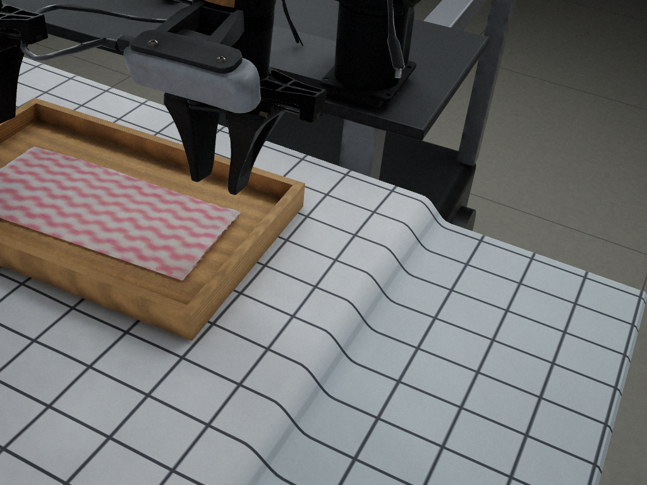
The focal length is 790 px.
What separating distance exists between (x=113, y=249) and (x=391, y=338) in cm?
22.9

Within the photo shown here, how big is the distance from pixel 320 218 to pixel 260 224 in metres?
0.07

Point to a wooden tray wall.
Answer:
[258,242]

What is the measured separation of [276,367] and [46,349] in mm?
160

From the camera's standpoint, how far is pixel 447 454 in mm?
532

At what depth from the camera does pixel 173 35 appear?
0.49 meters

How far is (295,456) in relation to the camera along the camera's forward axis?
51.6 cm

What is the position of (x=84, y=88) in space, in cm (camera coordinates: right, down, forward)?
(-25.5, -16.5, 84.5)

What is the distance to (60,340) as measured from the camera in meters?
0.56

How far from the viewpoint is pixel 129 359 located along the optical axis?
0.55 meters

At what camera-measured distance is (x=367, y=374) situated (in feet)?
1.91

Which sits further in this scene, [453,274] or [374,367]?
[453,274]

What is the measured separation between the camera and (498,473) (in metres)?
0.52

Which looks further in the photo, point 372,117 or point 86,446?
point 372,117

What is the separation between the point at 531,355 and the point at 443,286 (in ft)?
0.32

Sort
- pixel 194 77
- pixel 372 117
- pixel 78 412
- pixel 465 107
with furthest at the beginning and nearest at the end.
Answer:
pixel 465 107
pixel 372 117
pixel 78 412
pixel 194 77

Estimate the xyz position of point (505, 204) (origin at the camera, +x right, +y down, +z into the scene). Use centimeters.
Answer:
(47.7, -9.8, 207.2)

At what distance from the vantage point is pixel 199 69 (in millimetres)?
473
